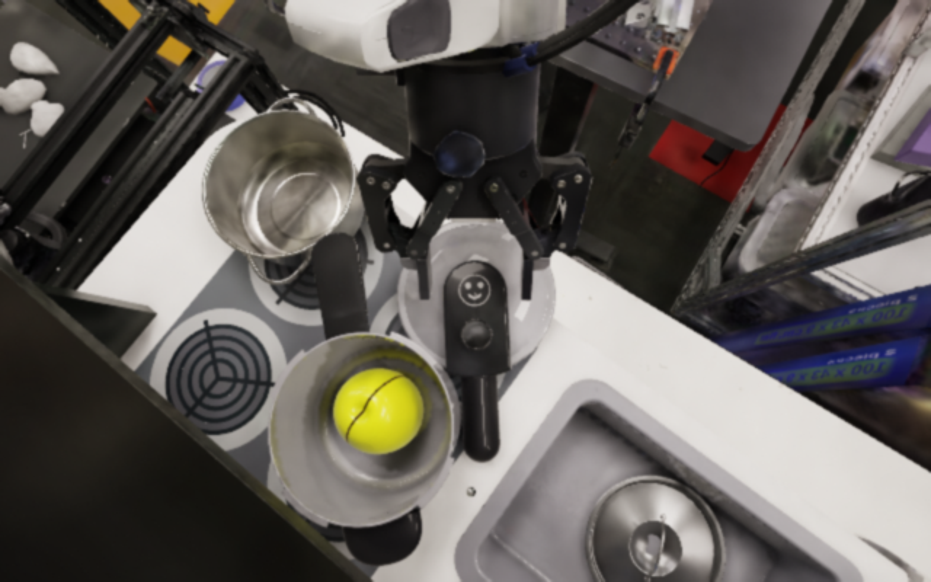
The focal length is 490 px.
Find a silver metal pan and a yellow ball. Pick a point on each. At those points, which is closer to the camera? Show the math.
Silver metal pan: at (281, 198), depth ≈ 43.4 cm
Yellow ball: at (403, 418), depth ≈ 33.9 cm
Depths: 33.9 < 43.4
Closer: yellow ball
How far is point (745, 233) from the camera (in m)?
1.648
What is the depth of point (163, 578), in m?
0.186
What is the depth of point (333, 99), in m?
2.006
